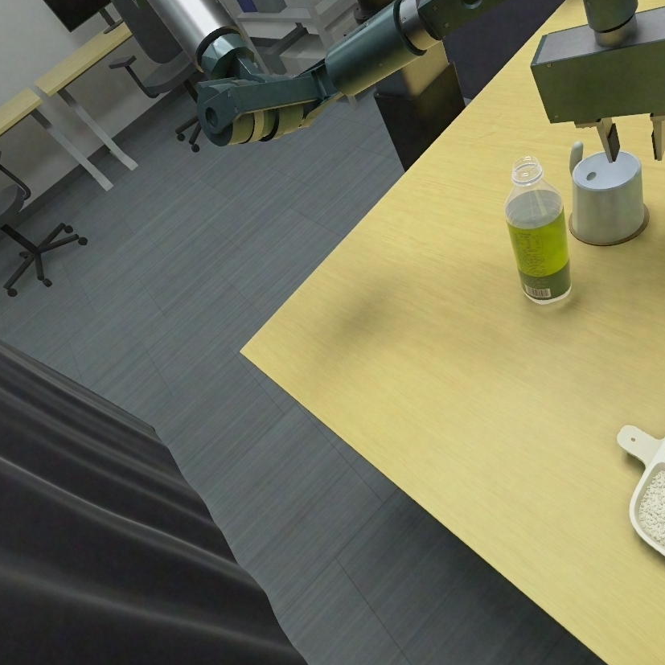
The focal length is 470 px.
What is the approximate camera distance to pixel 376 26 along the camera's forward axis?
42.5 centimetres

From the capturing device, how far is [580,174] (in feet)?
2.02

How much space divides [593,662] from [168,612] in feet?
2.81

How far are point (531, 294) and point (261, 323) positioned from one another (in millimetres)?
1524

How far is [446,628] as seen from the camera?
1115 millimetres

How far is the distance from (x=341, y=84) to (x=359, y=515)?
1.18 meters

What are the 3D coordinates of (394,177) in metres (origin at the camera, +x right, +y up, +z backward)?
(0.297, 0.742, -2.189)

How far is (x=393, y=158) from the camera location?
2.28 meters

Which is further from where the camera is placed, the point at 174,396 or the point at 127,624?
the point at 174,396

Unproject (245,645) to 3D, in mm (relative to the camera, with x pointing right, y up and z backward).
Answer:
(-179, -650, -1018)

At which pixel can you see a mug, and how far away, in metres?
[595,215], 0.589 metres

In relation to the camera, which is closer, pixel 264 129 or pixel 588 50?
pixel 588 50

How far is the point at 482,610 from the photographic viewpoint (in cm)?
110.1

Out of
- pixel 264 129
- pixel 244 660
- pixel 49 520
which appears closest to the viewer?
pixel 264 129

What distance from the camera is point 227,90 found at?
45.3 centimetres

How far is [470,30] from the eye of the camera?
194.2 cm

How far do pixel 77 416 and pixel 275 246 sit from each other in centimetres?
121.0

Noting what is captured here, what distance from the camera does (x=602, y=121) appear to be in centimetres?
49.5
